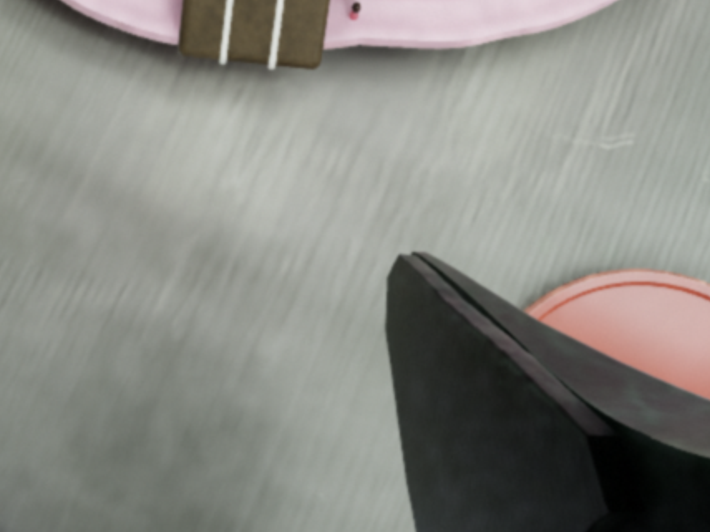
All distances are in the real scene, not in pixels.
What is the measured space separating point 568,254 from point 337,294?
0.181 feet

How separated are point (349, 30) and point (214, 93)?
36 millimetres

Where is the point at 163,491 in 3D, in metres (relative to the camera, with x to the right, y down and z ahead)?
(-0.043, 0.050, 0.207)

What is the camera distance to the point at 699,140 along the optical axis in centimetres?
24.2

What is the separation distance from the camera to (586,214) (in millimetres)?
234

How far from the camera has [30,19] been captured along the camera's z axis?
0.210m

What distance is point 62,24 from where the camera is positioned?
0.211 m

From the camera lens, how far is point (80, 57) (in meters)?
0.211

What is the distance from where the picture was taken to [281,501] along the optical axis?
21.3cm

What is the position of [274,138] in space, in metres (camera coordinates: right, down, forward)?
(-0.019, -0.030, 0.220)

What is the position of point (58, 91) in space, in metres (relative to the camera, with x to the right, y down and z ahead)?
(-0.070, -0.041, 0.210)

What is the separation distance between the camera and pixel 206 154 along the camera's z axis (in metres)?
0.216

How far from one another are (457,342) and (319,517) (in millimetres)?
105

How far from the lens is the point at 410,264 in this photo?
144 millimetres

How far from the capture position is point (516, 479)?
0.346 ft

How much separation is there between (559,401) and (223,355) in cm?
12.7
